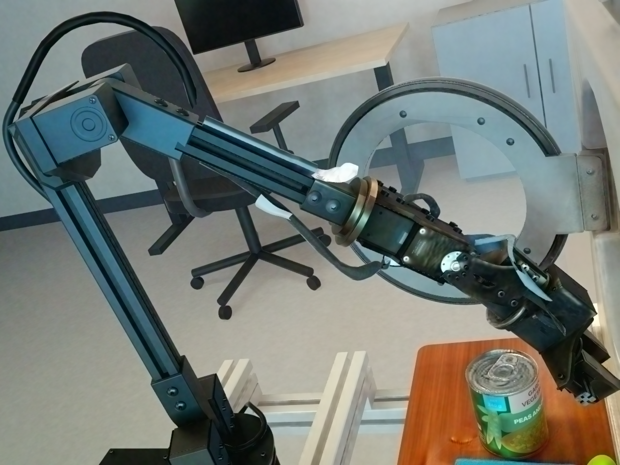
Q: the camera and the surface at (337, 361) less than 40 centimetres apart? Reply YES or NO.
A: NO.
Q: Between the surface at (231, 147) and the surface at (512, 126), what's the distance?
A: About 29.0 centimetres apart.
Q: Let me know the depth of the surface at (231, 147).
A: Its depth is about 40.2 centimetres.
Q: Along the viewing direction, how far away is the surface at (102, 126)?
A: About 35.4 centimetres from the camera.
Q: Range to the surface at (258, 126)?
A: Its depth is about 225.2 centimetres.
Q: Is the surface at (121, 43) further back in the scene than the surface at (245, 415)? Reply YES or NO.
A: YES.
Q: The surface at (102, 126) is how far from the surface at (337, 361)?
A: The distance is about 48.5 centimetres.
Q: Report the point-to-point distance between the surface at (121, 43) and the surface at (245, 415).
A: 181.4 centimetres or so.
